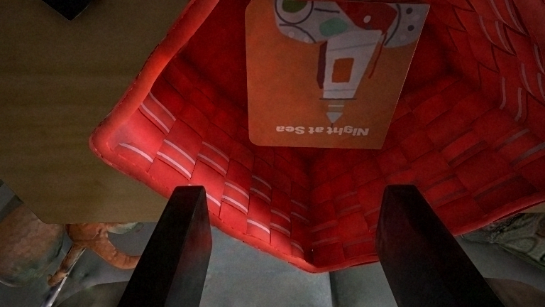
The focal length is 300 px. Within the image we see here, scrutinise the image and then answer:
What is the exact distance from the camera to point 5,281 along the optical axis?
30.53 inches

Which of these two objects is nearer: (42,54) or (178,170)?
(178,170)

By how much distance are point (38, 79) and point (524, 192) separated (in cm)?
25.7

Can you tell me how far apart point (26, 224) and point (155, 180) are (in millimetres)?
912

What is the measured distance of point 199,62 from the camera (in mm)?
169

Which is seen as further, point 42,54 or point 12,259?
point 12,259

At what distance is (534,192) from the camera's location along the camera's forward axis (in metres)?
0.114

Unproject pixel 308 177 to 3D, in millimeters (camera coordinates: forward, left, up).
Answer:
(209, -25, -17)

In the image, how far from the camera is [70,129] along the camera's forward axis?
0.209m

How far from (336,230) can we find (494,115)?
94 millimetres

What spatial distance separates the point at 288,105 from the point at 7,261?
95.9 centimetres

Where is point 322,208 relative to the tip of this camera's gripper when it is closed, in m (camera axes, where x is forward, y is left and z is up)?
(0.102, -0.025, -0.018)

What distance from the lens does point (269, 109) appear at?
14.4cm

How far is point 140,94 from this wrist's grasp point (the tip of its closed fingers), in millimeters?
57

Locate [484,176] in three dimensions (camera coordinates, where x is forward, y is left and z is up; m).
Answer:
(0.128, -0.091, -0.010)

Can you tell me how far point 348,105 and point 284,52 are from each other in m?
0.040

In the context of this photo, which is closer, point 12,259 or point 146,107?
point 146,107

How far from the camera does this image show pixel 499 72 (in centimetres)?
12.6

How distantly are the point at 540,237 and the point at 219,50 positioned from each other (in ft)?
3.956

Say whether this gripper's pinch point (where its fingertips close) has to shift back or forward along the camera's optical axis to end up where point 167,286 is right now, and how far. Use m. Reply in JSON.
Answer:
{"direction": "back", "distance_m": 0.033}

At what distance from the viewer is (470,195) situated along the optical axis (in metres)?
0.130

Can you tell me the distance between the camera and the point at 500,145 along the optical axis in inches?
5.04

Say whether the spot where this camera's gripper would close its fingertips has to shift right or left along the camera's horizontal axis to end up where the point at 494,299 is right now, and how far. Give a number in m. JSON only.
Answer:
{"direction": "right", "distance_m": 0.028}

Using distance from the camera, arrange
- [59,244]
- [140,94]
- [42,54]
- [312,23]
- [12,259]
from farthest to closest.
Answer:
[59,244] → [12,259] → [42,54] → [312,23] → [140,94]

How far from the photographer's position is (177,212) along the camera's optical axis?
65mm

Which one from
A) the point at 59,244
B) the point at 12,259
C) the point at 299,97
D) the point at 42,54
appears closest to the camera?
the point at 299,97

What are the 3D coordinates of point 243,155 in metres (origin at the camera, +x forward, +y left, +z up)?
(0.169, 0.016, -0.001)
